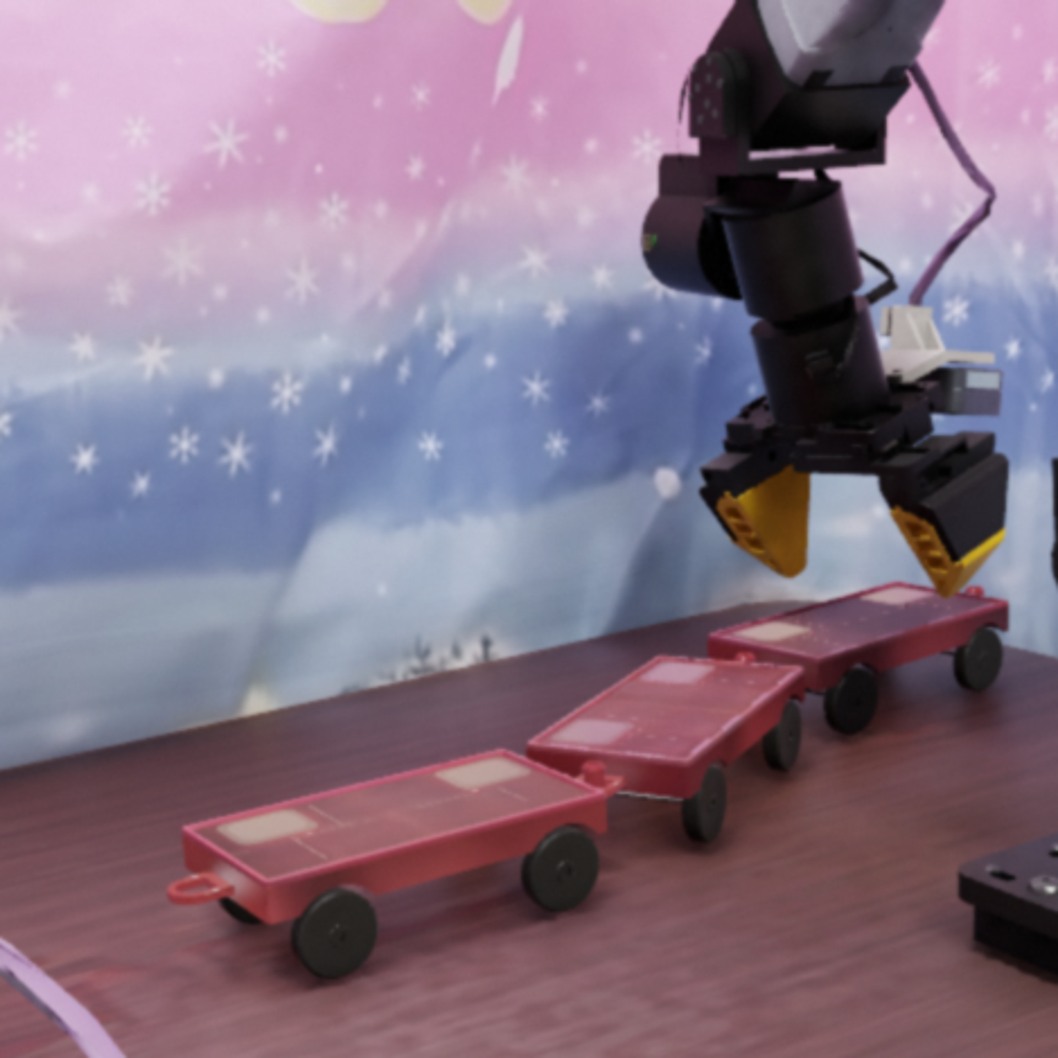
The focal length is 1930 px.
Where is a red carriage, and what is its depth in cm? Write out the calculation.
Location: (307, 840)
Opposite edges: (224, 911), (606, 818)
Apparent size = √((606 - 224)² + (911 - 818)²) = 393 px
True size ≈ 15.3 cm
Depth = focal length · true size / apparent size = 1930 · 15.3 / 393 = 75.1 cm
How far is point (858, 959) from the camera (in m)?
0.692
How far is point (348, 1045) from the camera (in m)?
0.651
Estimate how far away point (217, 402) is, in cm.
93.0
